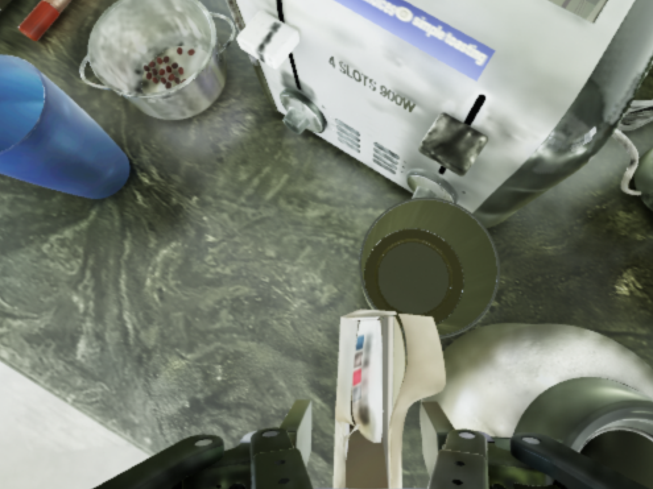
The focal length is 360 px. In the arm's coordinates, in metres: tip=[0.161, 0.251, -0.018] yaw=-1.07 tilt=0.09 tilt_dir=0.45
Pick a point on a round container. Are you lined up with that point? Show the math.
Round container: pixel (164, 17)
Where the gripper would land: (366, 421)
Gap right in the image: about -0.212 m
Gap up in the image: about 0.362 m
Image right, in the arm's axes = (cos(yaw), sin(yaw)) = (cos(-1.07), sin(-1.07)) = (0.480, -0.877)
Image up, in the arm's axes = (-sin(yaw), cos(yaw)) = (0.877, 0.480)
Move = gap right * image right + gap up * image up = -0.212 * (0.480, -0.877) + 0.362 * (0.877, 0.480) = (0.216, 0.360) m
Target = tip + move = (0.161, 0.251) + (0.216, 0.360) = (0.377, 0.611) m
Distance to move = sqrt(0.216^2 + 0.360^2) = 0.420 m
Lined up (within 0.02 m)? 0.420 >= 0.02, so no
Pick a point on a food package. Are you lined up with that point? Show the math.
Food package: pixel (370, 349)
Where the gripper would land: (366, 421)
Gap right in the image: about 0.002 m
Gap up in the image: about 0.031 m
Image right, in the arm's axes = (cos(yaw), sin(yaw)) = (cos(-1.07), sin(-1.07)) = (0.480, -0.877)
Image up, in the arm's axes = (-sin(yaw), cos(yaw)) = (0.877, 0.480)
Move = gap right * image right + gap up * image up = 0.002 * (0.480, -0.877) + 0.031 * (0.877, 0.480) = (0.028, 0.013) m
Target = tip + move = (0.161, 0.251) + (0.028, 0.013) = (0.189, 0.264) m
Distance to move = sqrt(0.028^2 + 0.013^2) = 0.031 m
Lined up (within 0.02 m)? 0.031 >= 0.02, so no
